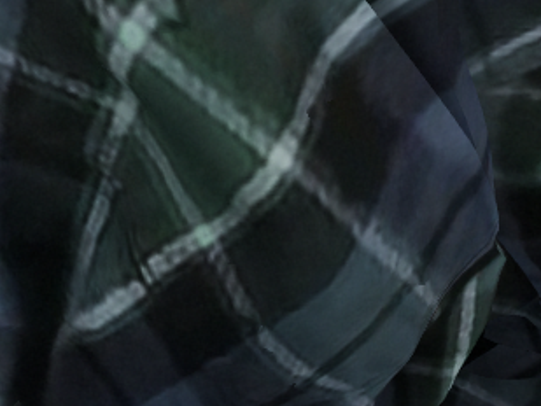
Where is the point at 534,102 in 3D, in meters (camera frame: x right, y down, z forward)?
(0.084, -0.031, 0.200)

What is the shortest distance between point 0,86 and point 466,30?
15.4 cm

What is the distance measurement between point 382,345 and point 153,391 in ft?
0.164

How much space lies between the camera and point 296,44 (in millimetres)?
97

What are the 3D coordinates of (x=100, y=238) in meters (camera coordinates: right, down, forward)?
(-0.038, 0.008, 0.121)

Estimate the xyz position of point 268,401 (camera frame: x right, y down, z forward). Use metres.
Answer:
(-0.001, 0.043, 0.117)

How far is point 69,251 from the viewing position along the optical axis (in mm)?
124

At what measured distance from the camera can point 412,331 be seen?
0.120m

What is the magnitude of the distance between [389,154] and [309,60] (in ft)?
0.077

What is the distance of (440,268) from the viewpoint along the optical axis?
4.72 inches

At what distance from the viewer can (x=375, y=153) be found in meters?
0.106

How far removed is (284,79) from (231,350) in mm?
52

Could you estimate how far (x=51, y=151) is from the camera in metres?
0.113

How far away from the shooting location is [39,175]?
116mm

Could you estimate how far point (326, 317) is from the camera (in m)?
0.105

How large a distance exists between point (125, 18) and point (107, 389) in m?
0.078

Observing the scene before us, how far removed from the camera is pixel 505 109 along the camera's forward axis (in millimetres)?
203

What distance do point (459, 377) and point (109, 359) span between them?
11.5 cm
